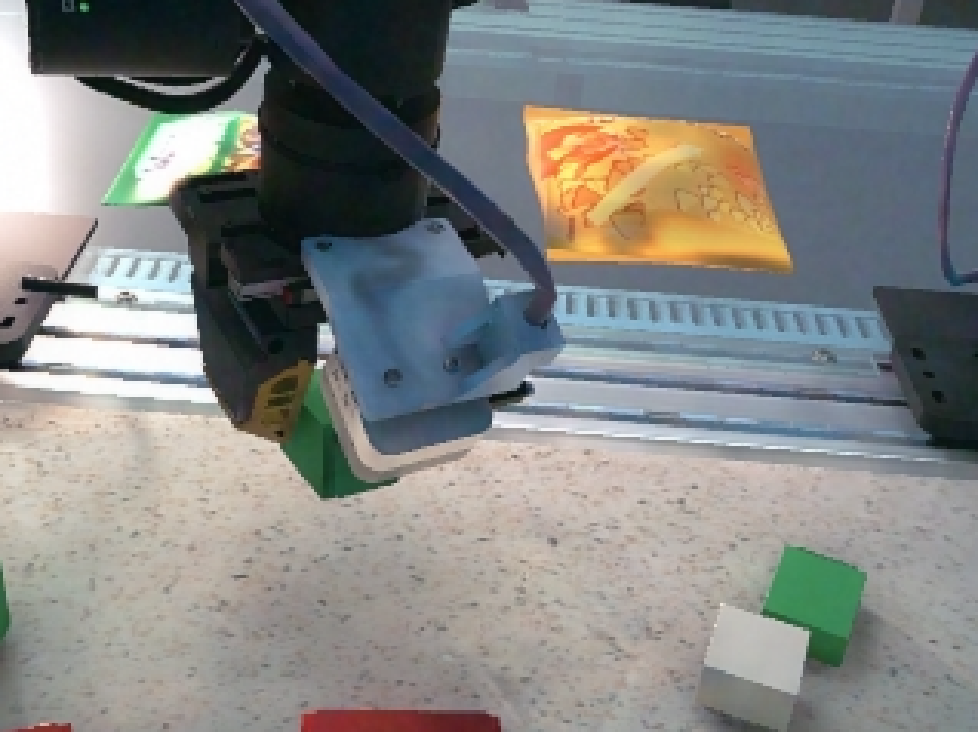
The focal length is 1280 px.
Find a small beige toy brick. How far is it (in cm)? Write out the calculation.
Position in the image: (767, 693)
Opposite edges: (737, 719), (769, 618)
Apparent span = sqrt((769 - 737)^2 + (719 - 618)^2) = 106 px
True span ≈ 3.7 cm
Distance = focal length * true span / apparent span = 1280 * 3.7 / 106 = 44.7 cm
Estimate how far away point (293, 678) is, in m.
0.45
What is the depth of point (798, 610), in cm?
46.8
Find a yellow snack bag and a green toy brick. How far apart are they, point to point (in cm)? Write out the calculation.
Yellow snack bag: at (582, 164), depth ≈ 73.8 cm
Green toy brick: at (801, 585), depth ≈ 47.9 cm
Gap in the image plane ≈ 19.7 cm
Depth gap = 73.8 - 47.9 = 25.9 cm
Distance = sqrt(gap in the image plane^2 + depth gap^2) = sqrt(19.7^2 + 25.9^2) = 32.5 cm
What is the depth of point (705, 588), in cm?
49.8
